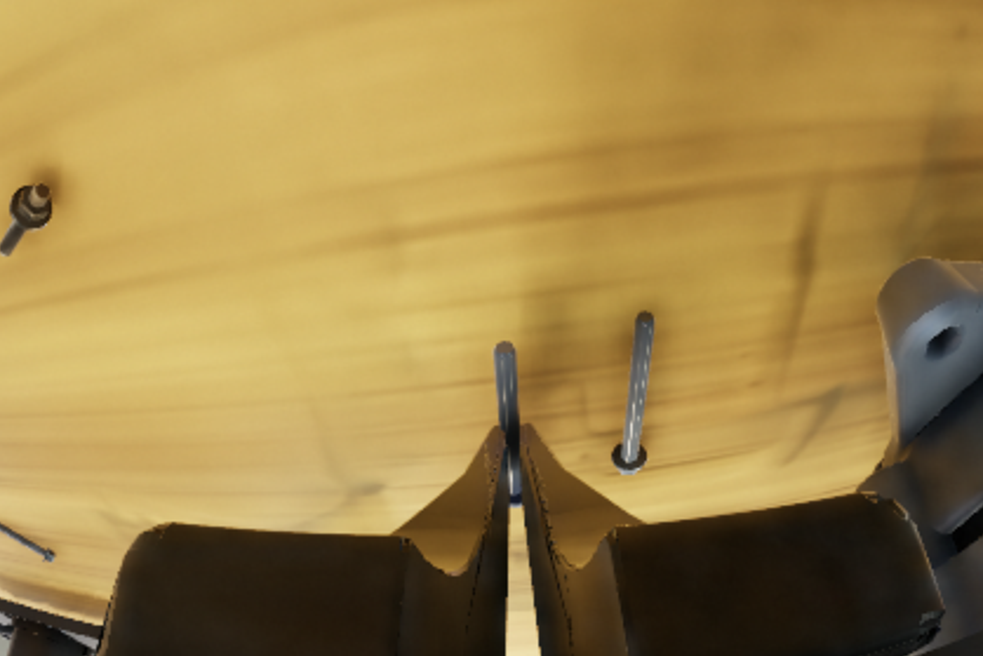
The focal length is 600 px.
The gap from the gripper tips to the through bolt at <629, 450> is around 0.043 m.
The side of the gripper that the short flanged screw at <22, 212> is on is the left.
The forward distance from the fingertips along the gripper's axis to the short flanged screw at <22, 212> is 0.006 m.
